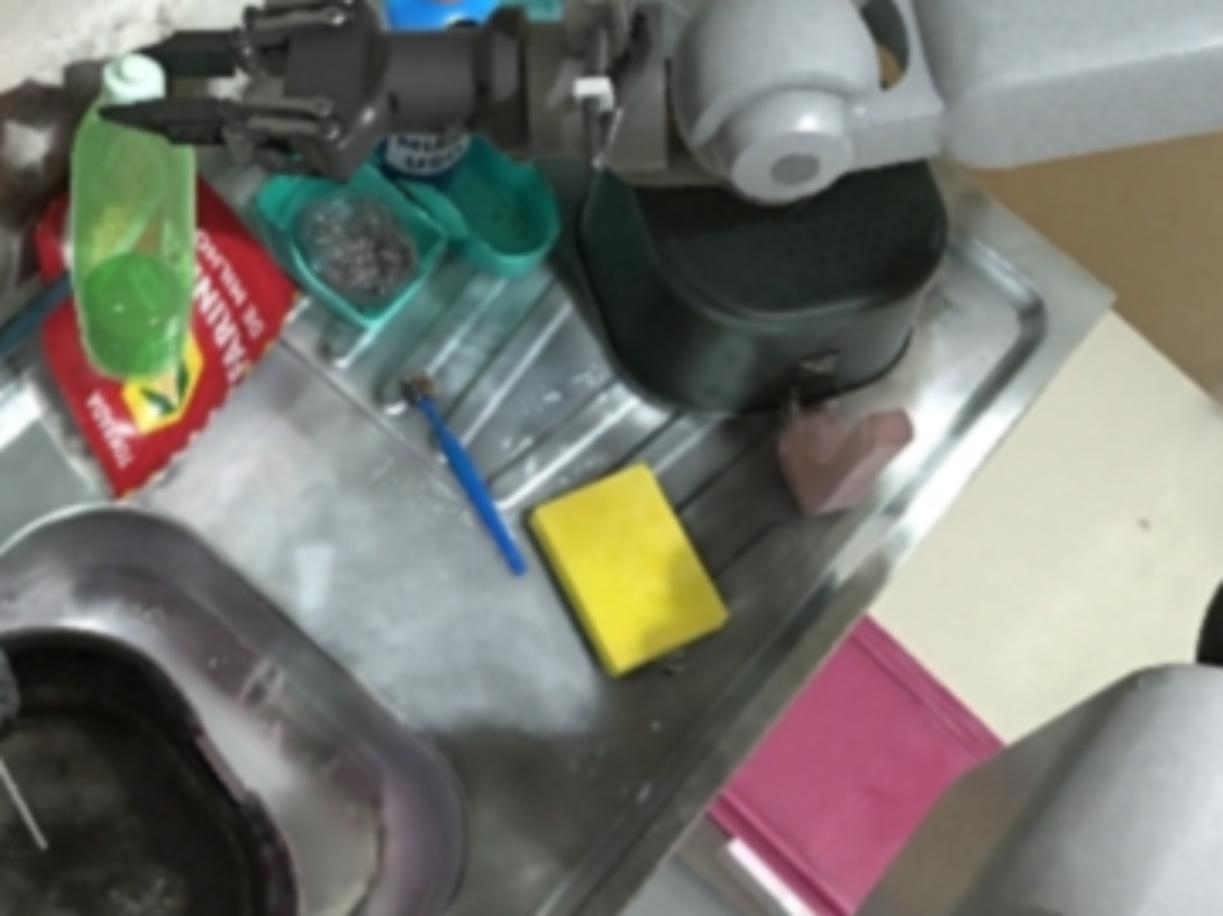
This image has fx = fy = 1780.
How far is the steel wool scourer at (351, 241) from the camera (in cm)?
116.4
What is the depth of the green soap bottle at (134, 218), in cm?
88.3
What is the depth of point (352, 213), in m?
1.163
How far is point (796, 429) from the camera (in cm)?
116.2
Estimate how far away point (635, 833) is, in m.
1.066
